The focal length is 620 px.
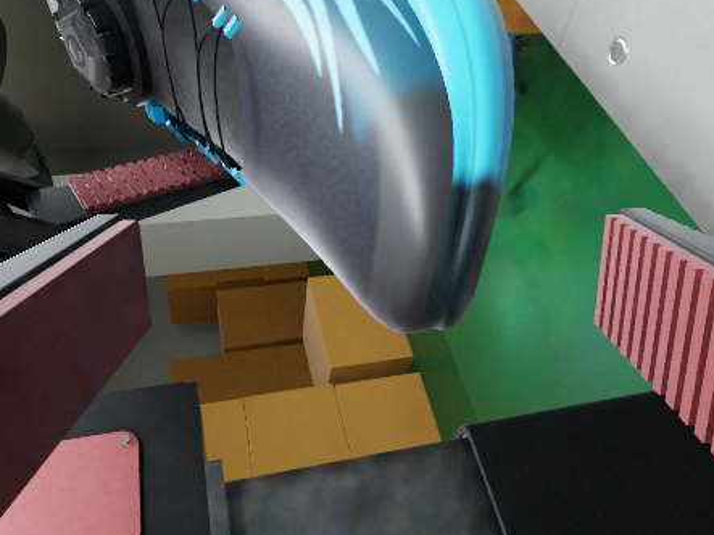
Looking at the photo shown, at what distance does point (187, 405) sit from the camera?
1.755ft

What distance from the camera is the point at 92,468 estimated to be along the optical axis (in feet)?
1.60

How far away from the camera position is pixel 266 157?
0.18 meters

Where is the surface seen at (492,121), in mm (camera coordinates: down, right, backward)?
(-31, 29, -132)

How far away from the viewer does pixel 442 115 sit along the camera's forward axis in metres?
0.13

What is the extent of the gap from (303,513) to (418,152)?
1.446 feet

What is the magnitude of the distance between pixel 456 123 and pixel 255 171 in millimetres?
81

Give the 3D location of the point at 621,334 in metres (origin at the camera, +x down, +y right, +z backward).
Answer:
(0.012, 0.046, -0.107)

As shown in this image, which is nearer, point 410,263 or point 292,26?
point 410,263

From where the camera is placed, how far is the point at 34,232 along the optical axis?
0.20 metres

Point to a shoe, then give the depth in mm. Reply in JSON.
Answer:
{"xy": [379, 99], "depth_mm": 137}

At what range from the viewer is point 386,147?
5.22 inches

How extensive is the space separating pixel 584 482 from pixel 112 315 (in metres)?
0.54

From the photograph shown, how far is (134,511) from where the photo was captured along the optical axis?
1.551 ft

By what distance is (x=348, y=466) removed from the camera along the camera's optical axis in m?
0.53

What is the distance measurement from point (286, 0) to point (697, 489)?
573mm

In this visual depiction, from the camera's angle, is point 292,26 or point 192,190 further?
point 192,190

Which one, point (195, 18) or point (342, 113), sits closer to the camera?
point (342, 113)
